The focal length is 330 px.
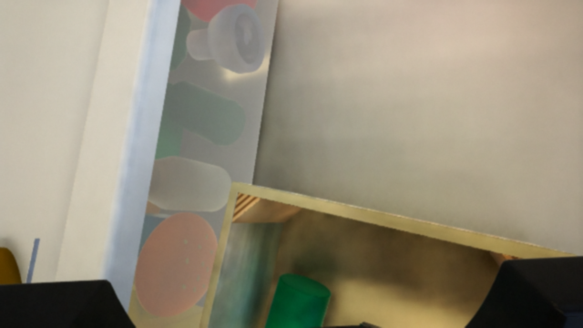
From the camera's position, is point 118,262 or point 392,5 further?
point 392,5

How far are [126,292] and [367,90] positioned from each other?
0.162 m

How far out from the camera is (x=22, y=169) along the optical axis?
13.8cm

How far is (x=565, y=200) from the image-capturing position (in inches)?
5.98

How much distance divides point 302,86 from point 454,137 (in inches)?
3.88

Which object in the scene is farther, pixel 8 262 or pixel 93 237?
pixel 8 262

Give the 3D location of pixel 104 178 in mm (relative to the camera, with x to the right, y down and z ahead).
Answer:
(-61, 5, 106)

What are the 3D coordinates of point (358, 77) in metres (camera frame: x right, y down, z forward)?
(0.042, -0.054, 0.204)

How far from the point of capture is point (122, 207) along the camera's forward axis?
4.08 inches

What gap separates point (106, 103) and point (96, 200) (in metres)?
0.033

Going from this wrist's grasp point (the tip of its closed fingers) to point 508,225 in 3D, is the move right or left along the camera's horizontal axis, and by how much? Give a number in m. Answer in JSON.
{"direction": "right", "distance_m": 0.101}

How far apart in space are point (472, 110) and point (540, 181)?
4.7cm

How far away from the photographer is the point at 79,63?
0.132 m

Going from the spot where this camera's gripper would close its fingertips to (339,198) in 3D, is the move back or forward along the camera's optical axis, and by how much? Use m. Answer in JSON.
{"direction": "forward", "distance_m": 0.049}

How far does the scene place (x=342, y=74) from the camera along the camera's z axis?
208mm

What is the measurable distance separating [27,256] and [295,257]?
12.9cm

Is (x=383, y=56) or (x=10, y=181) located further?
(x=383, y=56)

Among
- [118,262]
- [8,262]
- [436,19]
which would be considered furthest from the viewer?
[436,19]

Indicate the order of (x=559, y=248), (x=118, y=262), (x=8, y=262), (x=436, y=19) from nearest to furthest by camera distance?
(x=118, y=262)
(x=8, y=262)
(x=559, y=248)
(x=436, y=19)

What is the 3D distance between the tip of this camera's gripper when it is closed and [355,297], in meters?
0.045

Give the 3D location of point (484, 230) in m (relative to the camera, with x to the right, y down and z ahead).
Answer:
(0.096, 0.033, 0.163)

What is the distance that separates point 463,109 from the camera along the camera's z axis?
176 mm

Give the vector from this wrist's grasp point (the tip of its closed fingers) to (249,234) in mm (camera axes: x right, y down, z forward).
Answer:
(-27, -40, 21)

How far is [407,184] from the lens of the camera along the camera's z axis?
0.596 ft

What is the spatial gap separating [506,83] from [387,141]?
0.216 feet

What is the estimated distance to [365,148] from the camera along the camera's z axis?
0.639 feet

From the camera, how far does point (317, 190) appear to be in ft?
0.667
